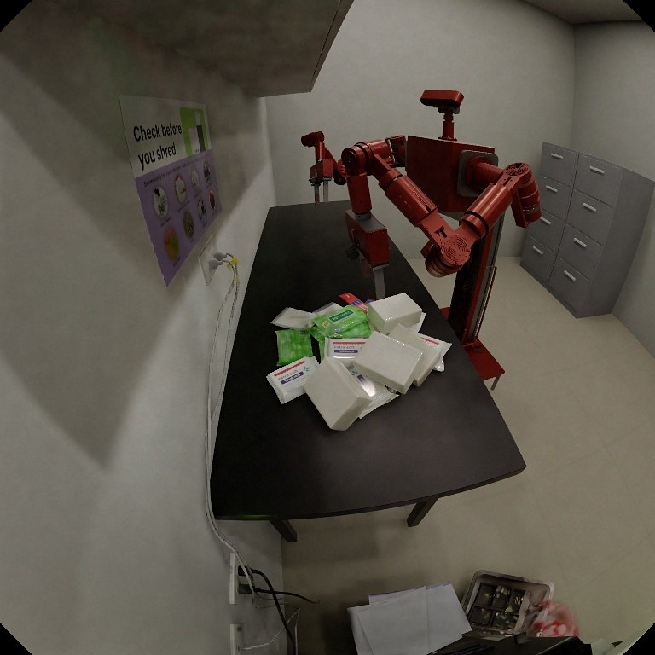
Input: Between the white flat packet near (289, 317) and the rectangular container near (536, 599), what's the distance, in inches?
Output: 54.5
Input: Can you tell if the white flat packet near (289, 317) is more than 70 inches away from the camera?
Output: no
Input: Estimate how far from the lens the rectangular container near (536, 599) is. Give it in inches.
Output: 23.6
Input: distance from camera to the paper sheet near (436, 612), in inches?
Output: 21.7
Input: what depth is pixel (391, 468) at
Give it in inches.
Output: 19.5
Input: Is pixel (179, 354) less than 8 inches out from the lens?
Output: no
